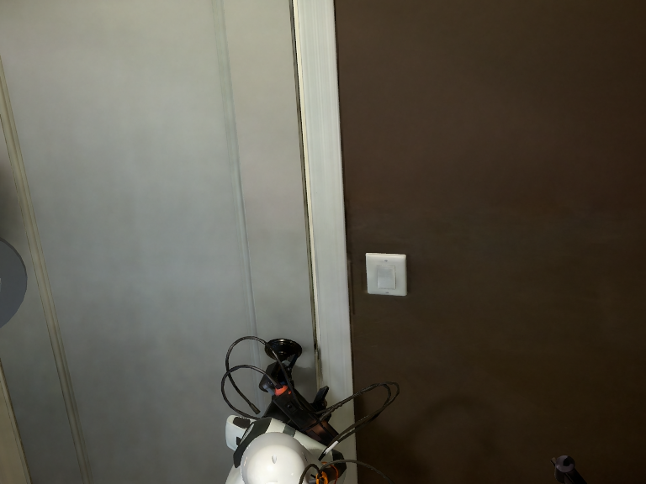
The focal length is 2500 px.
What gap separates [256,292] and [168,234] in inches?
8.31

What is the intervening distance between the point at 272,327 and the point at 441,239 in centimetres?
42.7

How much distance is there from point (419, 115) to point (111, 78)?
0.497 meters

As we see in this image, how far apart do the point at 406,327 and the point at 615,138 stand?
26.17 inches

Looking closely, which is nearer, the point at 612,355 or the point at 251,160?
the point at 251,160

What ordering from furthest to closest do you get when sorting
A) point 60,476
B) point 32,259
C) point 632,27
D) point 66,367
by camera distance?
point 60,476 → point 66,367 → point 32,259 → point 632,27

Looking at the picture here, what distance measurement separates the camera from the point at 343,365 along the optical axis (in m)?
4.603

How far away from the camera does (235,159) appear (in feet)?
13.602

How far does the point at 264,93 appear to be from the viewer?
399.5 centimetres

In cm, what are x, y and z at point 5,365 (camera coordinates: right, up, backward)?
(-59.8, -23.4, -471.9)

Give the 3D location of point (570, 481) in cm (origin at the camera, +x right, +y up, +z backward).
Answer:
(40.1, -38.8, -405.6)

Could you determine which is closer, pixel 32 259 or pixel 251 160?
pixel 251 160

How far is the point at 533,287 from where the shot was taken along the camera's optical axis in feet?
14.315

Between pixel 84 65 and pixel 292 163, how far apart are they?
391 mm

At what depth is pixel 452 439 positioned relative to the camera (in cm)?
479.6

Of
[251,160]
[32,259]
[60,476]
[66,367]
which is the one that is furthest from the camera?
[60,476]

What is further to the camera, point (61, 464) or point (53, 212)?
point (61, 464)

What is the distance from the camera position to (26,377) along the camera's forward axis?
4.747 metres

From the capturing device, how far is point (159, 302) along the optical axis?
4.520 m

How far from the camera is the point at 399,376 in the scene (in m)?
4.631

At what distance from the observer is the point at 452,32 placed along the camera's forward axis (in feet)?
12.568

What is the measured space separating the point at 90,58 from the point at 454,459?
4.238 feet

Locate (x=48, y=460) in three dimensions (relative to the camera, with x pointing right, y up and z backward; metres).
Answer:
(-0.548, -0.437, -4.993)
